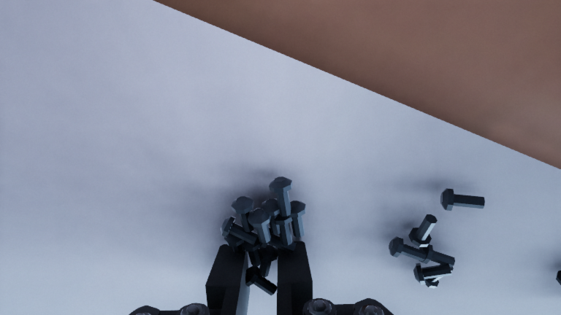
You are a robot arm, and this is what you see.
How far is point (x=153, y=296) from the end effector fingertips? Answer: ~1.5 inches
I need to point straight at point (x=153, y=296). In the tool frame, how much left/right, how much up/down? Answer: 1.4 inches left, then 0.6 inches down
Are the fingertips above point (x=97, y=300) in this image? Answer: yes
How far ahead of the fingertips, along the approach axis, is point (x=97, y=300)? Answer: ~0.3 inches
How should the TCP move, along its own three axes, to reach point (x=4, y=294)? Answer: 3.2 inches left, then 0.6 inches down, then 0.2 inches forward
